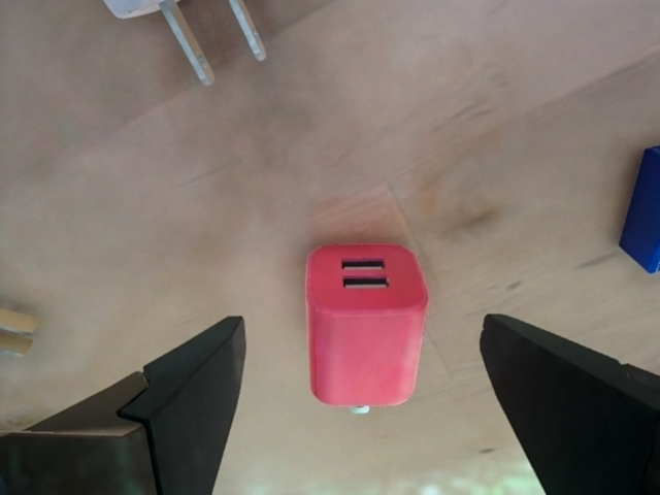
**Question:** Distance of the pink red adapter @ column 374, row 368 from the lens (millimeters)? Format: JSON
**Answer:** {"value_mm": 115}

**Question:** Distance of the point at column 35, row 144 from the lens (millimeters)? Format: JSON
**Answer:** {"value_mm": 113}

**Question:** Distance of the point at column 240, row 59 from the lens (millimeters)? Format: JSON
**Answer:** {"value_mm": 102}

**Question:** Distance of the point at column 80, row 205 from the lens (millimeters)? Format: JSON
**Answer:** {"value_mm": 123}

